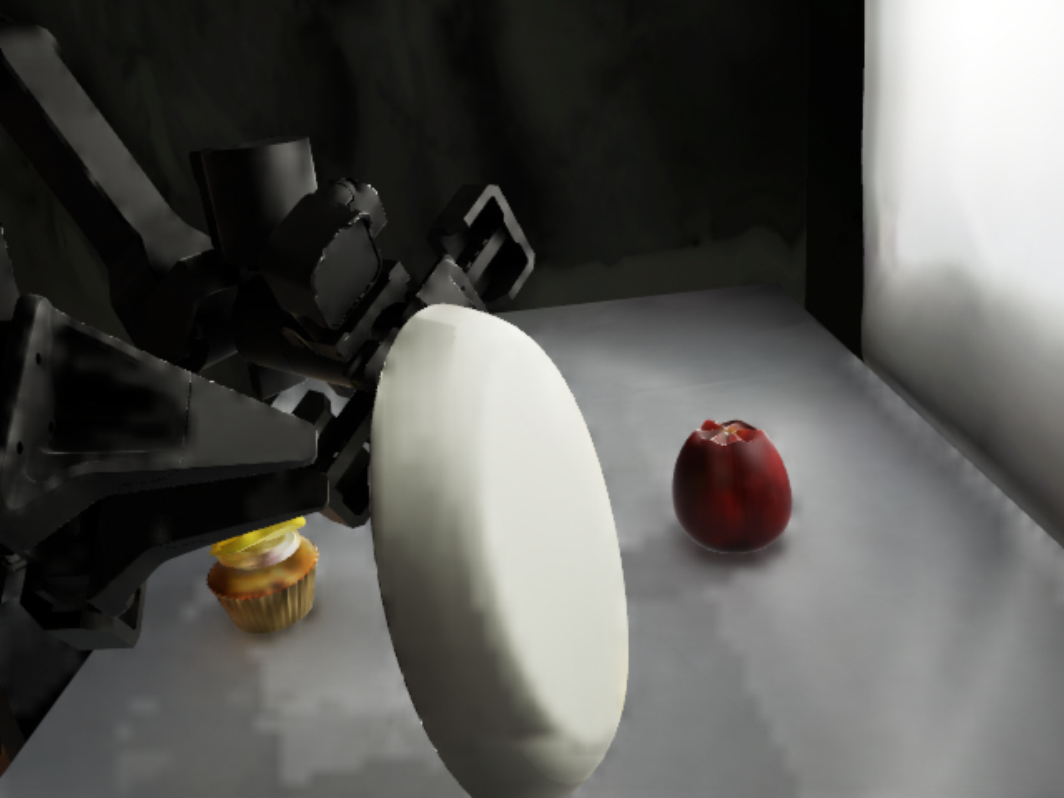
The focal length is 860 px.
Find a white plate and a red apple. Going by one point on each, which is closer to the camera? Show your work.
White plate: pixel (547, 632), depth ≈ 28.8 cm
Red apple: pixel (743, 476), depth ≈ 52.0 cm
Depths: 28.8 < 52.0
Answer: white plate
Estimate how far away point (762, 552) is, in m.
0.550
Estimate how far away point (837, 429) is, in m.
0.700
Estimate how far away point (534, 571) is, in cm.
29.0
